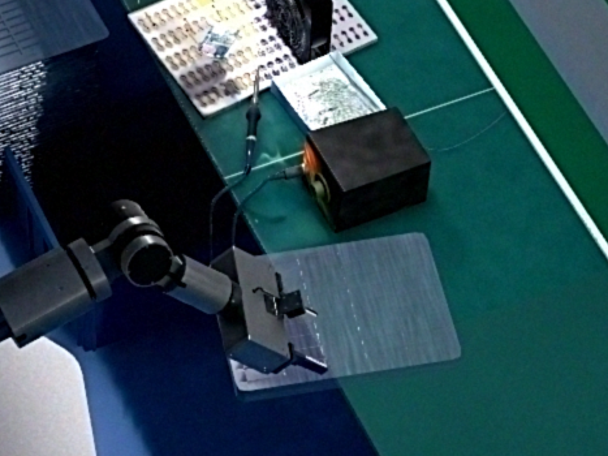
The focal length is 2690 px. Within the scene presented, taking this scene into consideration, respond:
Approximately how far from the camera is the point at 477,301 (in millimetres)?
4002

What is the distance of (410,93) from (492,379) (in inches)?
21.78

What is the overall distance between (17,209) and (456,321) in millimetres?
1307

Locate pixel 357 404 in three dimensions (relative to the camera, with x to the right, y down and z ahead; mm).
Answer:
(77, 254, 3881)

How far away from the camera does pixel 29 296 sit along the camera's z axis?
126.00 inches

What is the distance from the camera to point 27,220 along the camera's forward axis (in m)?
4.932

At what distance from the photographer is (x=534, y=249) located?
160.05 inches

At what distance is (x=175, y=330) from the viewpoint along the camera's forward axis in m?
4.909

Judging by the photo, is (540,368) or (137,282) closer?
(137,282)

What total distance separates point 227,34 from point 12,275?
115.1 centimetres

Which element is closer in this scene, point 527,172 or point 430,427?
point 430,427

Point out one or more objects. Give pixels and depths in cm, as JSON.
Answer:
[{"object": "white tray", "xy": [305, 73], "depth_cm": 424.9}, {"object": "black soldering station", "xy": [365, 189], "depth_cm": 401.1}, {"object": "black fume fan", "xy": [307, 11], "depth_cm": 416.4}, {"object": "work board", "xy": [240, 68], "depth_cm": 425.1}]

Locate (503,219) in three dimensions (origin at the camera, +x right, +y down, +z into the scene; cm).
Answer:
(30.2, -1.3, 409.8)

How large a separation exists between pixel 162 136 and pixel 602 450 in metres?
1.493

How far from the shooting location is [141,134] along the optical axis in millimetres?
5050

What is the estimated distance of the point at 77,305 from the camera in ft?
10.569

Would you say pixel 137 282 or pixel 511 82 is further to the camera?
pixel 511 82

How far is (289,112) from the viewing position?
13.773ft
